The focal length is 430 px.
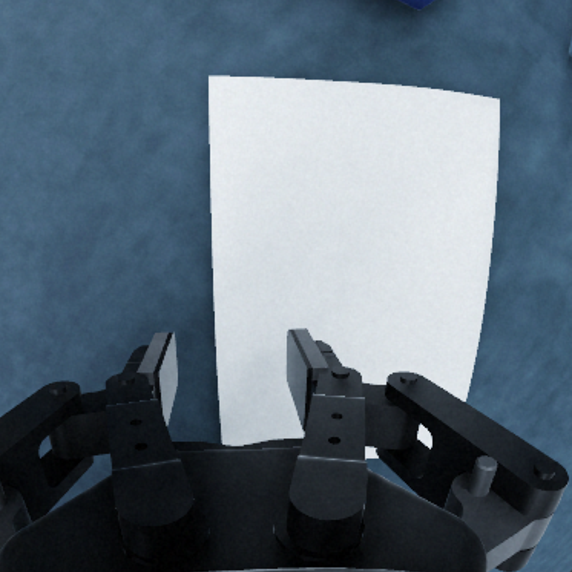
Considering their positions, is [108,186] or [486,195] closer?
[108,186]

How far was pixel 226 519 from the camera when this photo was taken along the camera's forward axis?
0.064 meters

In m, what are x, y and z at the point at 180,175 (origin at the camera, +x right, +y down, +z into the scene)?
(-0.047, -0.050, 0.186)

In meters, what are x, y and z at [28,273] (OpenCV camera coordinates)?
(-0.127, -0.007, 0.186)

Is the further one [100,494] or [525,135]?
[525,135]

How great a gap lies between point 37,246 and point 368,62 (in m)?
0.183

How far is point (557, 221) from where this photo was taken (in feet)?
0.724

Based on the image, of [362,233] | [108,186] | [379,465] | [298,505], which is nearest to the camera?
[298,505]

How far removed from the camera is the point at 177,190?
188mm

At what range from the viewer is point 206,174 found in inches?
7.39

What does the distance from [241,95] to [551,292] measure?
20.9 centimetres

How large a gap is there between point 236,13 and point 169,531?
199mm

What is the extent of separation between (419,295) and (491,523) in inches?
6.09

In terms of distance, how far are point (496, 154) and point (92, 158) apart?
0.659 ft

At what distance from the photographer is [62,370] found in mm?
202

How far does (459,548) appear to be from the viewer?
5.7 cm

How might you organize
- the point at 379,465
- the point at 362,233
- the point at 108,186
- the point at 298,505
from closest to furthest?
1. the point at 298,505
2. the point at 108,186
3. the point at 362,233
4. the point at 379,465

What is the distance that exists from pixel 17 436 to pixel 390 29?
0.219 metres

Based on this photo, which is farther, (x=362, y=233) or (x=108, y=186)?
(x=362, y=233)

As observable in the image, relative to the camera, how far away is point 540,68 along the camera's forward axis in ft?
0.641

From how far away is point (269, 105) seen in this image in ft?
0.593

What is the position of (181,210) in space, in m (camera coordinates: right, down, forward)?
(-0.047, -0.035, 0.190)

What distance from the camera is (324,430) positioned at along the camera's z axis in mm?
82
